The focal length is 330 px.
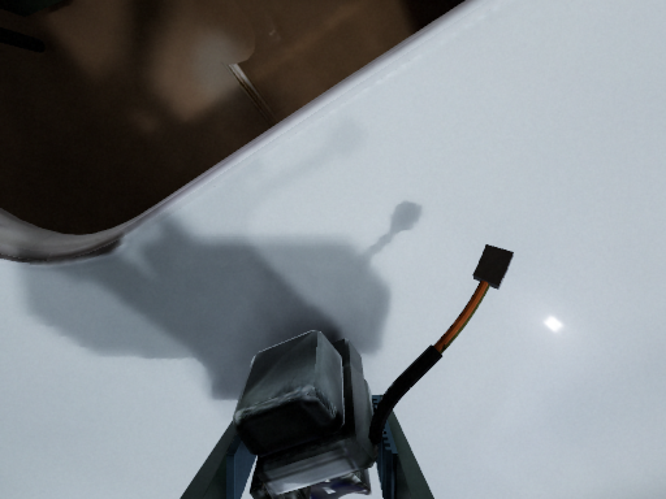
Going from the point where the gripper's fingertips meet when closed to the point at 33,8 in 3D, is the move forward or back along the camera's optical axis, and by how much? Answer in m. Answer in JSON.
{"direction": "forward", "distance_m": 0.550}

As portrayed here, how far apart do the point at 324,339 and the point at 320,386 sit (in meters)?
0.029

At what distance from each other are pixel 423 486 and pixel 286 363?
0.064 metres

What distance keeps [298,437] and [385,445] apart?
0.033 metres

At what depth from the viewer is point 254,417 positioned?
0.118m

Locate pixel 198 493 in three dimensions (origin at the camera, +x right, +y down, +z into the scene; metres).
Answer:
(-0.041, 0.074, 0.099)

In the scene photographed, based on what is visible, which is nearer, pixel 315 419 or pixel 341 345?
pixel 315 419

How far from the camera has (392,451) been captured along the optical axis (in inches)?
4.67

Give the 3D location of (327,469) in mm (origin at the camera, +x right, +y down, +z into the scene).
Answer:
(-2, 81, 119)

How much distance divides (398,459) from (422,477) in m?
0.012

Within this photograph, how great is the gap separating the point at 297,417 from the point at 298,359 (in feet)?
0.075

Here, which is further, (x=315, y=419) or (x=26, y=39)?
(x=26, y=39)

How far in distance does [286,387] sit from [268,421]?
13 millimetres

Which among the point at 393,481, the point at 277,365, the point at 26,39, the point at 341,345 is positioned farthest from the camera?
the point at 26,39

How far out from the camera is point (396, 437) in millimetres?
127

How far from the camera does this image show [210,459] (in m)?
0.114

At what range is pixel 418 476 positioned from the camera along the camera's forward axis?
106 mm

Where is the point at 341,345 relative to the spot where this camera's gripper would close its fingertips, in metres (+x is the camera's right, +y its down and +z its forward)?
(0.012, -0.036, 0.003)

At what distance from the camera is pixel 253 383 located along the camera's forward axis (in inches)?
5.22

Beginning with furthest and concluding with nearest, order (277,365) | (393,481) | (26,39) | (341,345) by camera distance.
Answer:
(26,39)
(341,345)
(277,365)
(393,481)

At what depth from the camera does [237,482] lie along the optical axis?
0.121 meters

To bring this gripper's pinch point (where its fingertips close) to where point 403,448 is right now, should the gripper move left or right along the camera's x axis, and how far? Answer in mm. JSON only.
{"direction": "right", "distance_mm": 34}

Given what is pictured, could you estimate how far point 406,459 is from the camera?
0.114 metres

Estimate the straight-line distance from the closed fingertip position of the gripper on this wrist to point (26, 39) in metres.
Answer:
1.078

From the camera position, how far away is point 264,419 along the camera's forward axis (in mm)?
117

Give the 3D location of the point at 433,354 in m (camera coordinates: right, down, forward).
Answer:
(0.033, 0.034, 0.106)

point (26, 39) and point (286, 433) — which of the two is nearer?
point (286, 433)
